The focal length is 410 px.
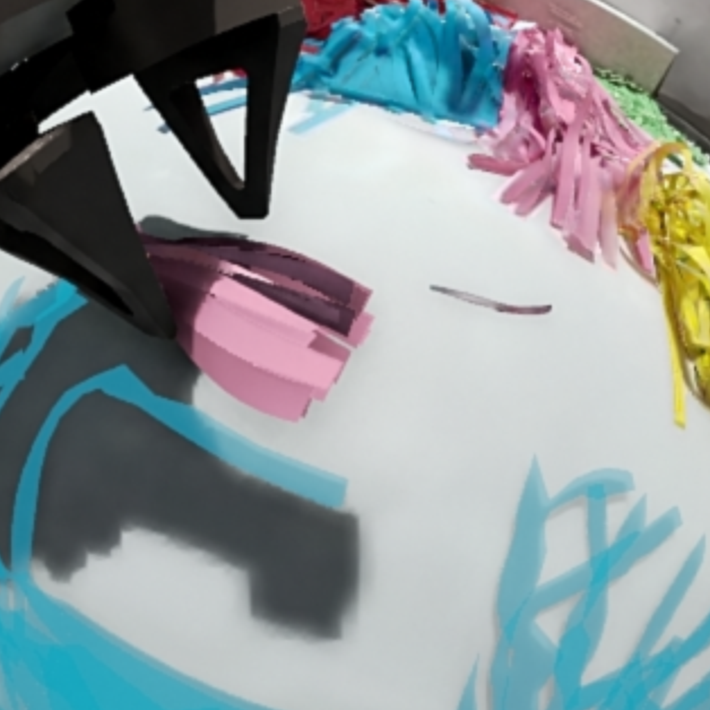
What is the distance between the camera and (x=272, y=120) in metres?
0.113

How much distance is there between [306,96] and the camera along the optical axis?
22.8 cm

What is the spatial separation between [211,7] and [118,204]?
0.052 m

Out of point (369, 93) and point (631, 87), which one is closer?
point (369, 93)

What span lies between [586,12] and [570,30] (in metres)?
0.044

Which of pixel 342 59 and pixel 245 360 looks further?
pixel 342 59

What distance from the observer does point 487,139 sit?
0.729 feet

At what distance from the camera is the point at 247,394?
0.108 m

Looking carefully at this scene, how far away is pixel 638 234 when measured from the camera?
0.211 metres

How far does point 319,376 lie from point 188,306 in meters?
0.046

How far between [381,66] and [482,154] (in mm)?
108

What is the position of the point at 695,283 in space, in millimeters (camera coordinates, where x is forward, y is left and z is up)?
(182, -205, 44)

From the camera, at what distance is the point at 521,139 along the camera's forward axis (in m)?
0.240

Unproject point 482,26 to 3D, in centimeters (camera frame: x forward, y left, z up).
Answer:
(21.1, -8.5, 23.4)

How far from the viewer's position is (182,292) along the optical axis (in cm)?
11.6

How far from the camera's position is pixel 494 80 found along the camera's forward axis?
0.776 feet

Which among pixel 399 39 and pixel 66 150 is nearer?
pixel 66 150

